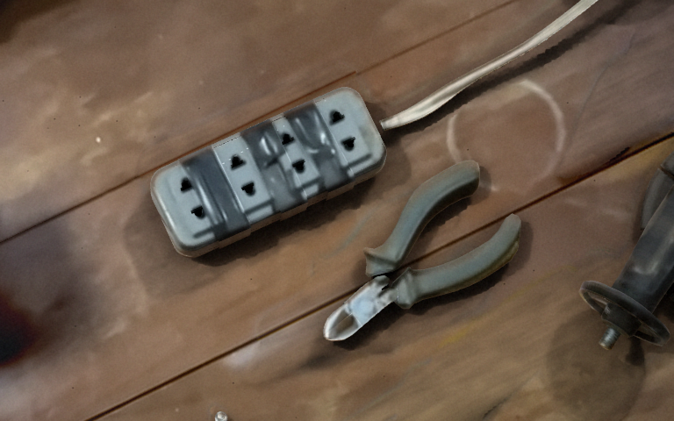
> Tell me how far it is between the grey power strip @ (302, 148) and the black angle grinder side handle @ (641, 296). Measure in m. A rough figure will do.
0.2 m
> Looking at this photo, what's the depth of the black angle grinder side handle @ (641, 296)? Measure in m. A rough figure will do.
1.3 m
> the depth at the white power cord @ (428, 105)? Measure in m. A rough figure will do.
1.4 m
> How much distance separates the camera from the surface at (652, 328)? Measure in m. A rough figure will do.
1.3 m
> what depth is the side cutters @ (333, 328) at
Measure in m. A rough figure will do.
1.3 m
